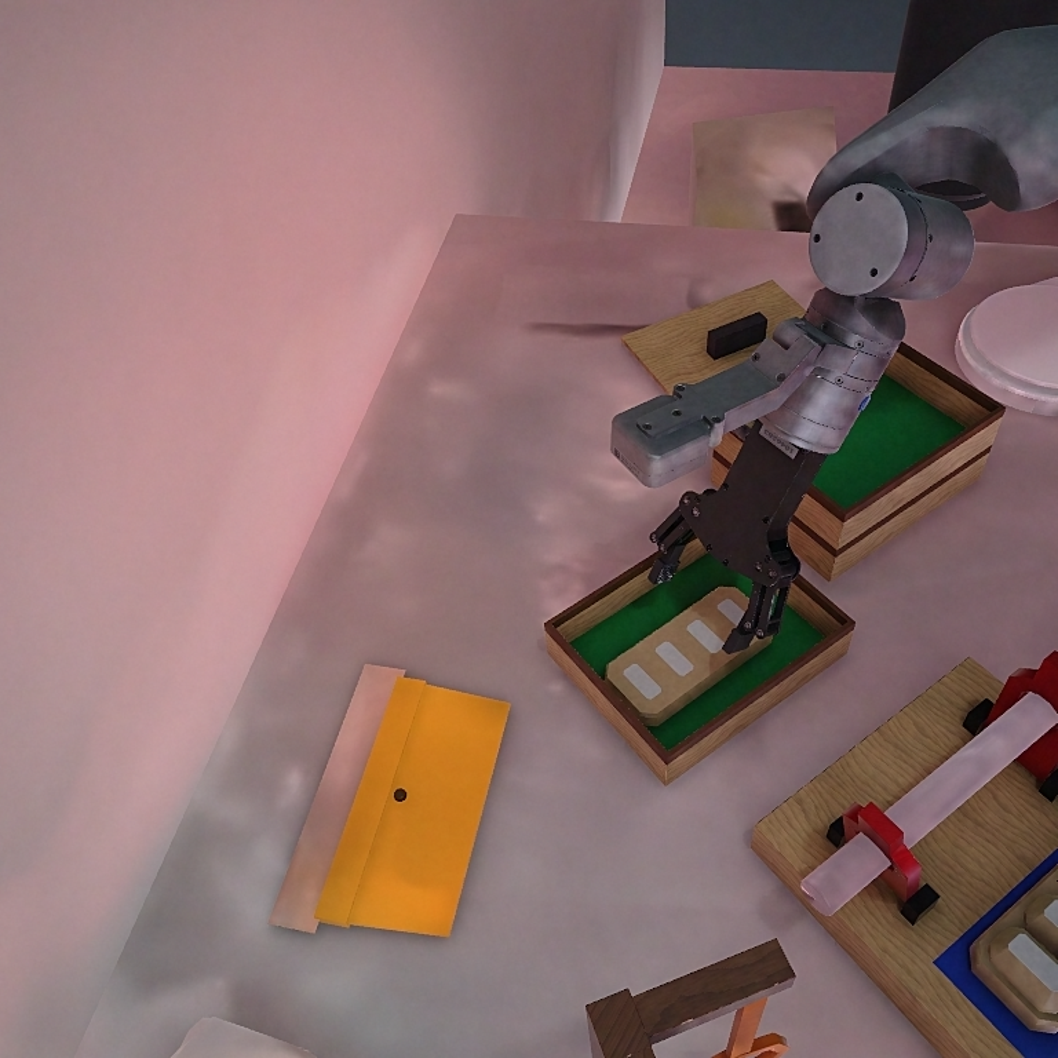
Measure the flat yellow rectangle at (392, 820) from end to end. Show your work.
True size ≈ 17.5 cm
Edges: (359, 925), (435, 686)
Size in pixels = √((435 - 359)² + (925 - 686)²) = 251 px
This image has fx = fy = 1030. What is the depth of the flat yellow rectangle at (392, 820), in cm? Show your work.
Distance from the camera = focal length · true size / size in pixels = 1030 · 17.5 / 251 = 71.8 cm
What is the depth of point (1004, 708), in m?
0.634
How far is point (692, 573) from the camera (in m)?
0.806
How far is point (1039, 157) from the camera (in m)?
0.539
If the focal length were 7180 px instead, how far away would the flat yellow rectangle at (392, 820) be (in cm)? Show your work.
Distance from the camera = focal length · true size / size in pixels = 7180 · 17.5 / 251 = 500.6 cm
